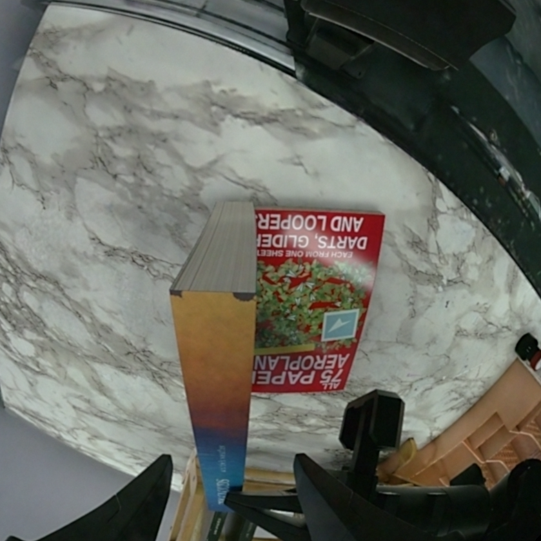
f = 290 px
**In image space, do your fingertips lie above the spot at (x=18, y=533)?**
Yes.

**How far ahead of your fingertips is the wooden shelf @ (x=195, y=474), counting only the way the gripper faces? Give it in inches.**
5.4in in the pointing direction.

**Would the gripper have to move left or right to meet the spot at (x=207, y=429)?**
Left for the spot at (x=207, y=429).

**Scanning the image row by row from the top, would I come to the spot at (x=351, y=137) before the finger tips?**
Yes.

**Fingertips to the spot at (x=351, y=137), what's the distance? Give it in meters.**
My estimate: 0.231m.

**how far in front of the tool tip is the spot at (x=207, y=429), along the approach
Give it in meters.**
0.014m or so.

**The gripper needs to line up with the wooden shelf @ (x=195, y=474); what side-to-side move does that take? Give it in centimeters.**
4.3cm to the left to line up with the wooden shelf @ (x=195, y=474).

